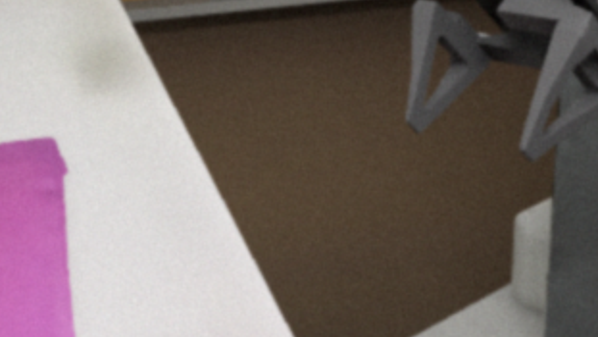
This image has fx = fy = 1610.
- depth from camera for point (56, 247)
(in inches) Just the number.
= 44.3
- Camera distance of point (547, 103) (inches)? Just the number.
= 36.7
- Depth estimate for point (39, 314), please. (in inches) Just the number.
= 41.2
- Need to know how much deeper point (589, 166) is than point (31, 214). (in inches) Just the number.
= 17.9
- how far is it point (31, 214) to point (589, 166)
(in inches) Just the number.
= 26.2
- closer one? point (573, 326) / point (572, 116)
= point (572, 116)
